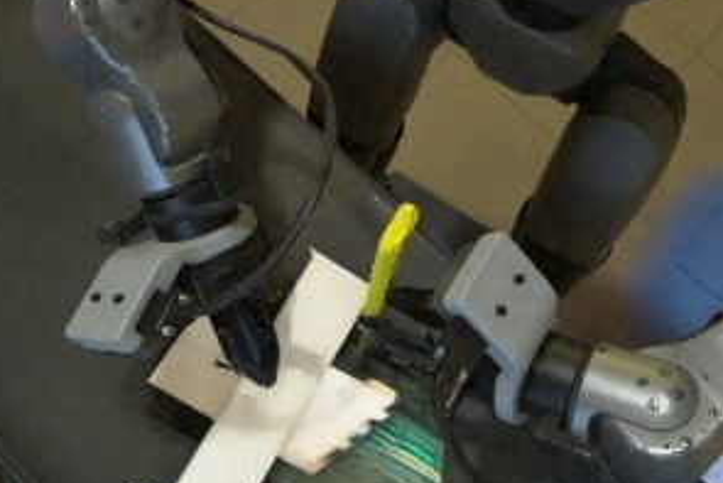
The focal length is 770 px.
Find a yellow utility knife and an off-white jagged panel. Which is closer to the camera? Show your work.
Yellow utility knife: at (398, 229), depth: about 39.8 cm
Off-white jagged panel: at (334, 418), depth: about 50.0 cm
Depths: 39.8 < 50.0
Closer: yellow utility knife
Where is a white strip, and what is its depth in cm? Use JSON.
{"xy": [248, 444], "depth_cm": 48.6}
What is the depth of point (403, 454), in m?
0.504
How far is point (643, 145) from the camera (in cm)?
63.4
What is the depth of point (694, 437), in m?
0.365
